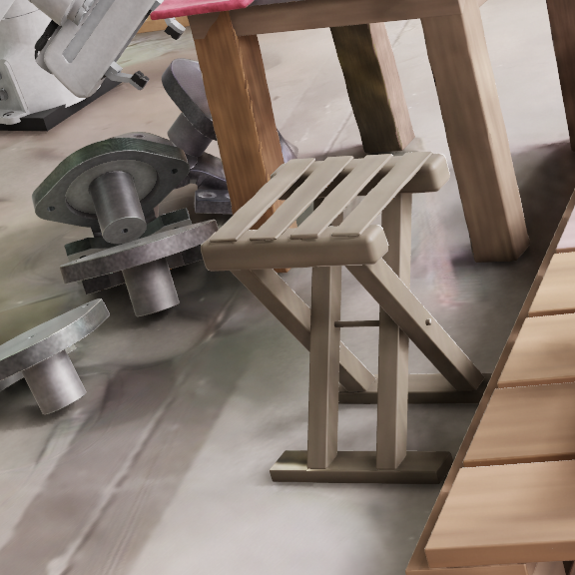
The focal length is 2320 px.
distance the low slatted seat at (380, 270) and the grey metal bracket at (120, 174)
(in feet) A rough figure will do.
about 2 feet
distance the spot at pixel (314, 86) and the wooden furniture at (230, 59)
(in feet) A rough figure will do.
about 2 feet
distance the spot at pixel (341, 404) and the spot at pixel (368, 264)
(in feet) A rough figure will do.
about 1 foot
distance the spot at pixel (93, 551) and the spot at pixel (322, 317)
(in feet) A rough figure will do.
about 1 foot
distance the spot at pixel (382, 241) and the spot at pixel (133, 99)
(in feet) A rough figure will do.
about 4 feet
